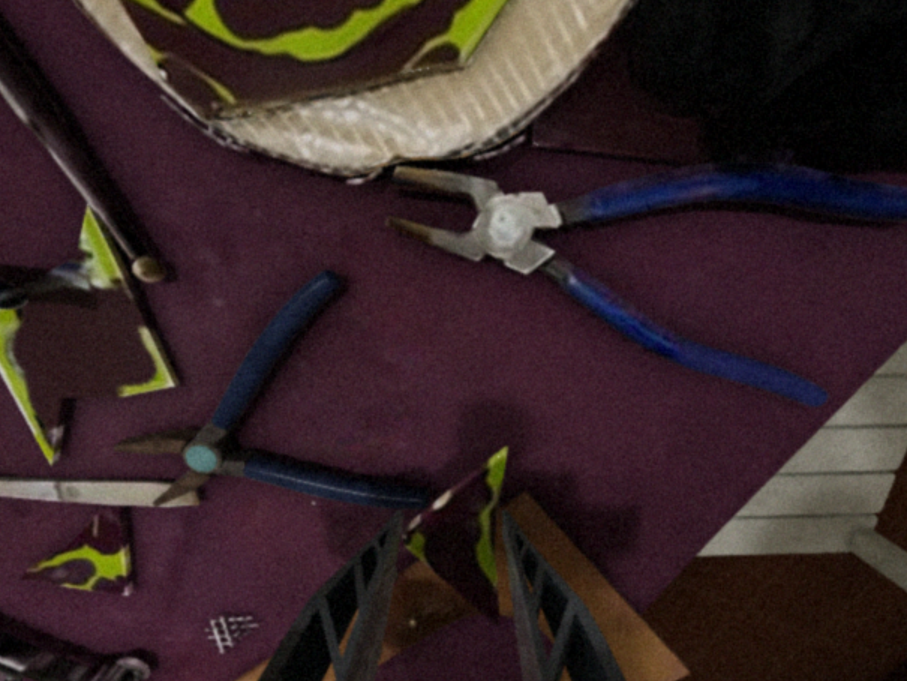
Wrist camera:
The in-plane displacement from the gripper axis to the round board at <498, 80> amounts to 0.6 inches right and 5.8 inches up.
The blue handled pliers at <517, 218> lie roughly 4.4 inches from the fingertips.
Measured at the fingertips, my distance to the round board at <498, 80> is 6.0 inches.
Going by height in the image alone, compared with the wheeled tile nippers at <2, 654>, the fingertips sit higher.
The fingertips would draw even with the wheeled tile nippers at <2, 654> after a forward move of 0.7 inches.
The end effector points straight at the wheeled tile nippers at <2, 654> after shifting 9.4 inches left and 4.2 inches down.
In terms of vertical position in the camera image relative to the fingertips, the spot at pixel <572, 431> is further up.
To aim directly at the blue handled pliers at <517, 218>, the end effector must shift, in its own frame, up.
